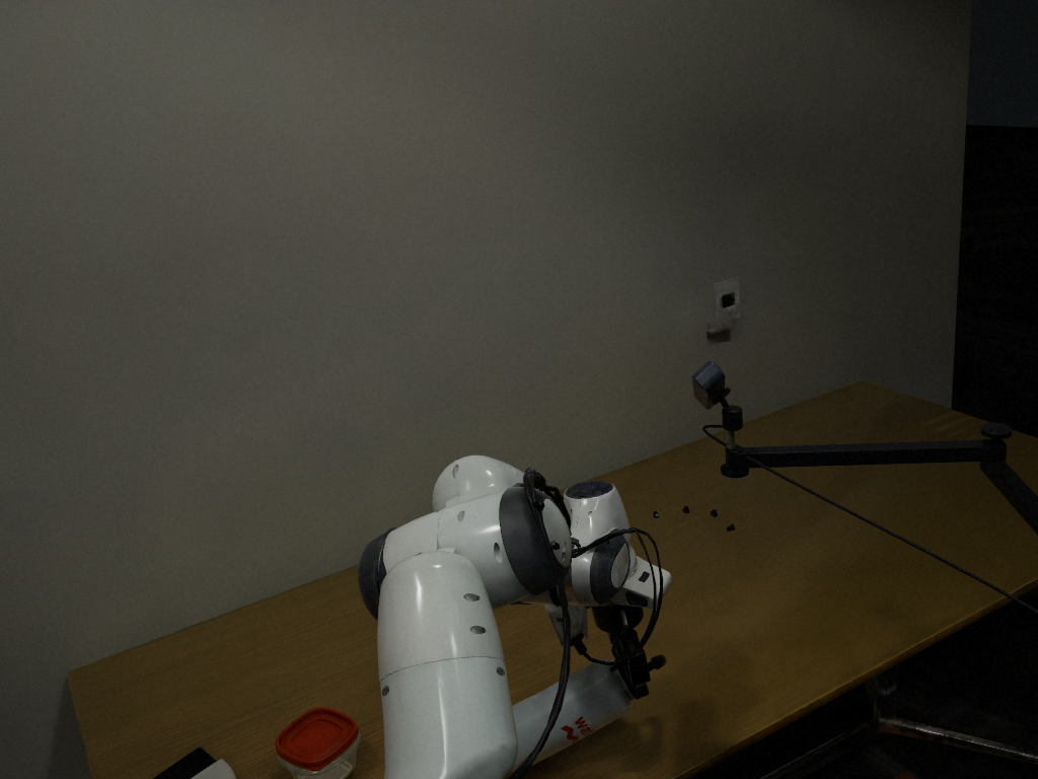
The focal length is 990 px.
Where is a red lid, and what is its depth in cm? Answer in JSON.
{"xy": [301, 747], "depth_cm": 152.6}
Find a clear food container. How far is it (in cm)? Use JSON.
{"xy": [338, 768], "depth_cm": 151.9}
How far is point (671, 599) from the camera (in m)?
1.924
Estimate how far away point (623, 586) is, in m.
1.403
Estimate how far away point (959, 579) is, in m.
1.887
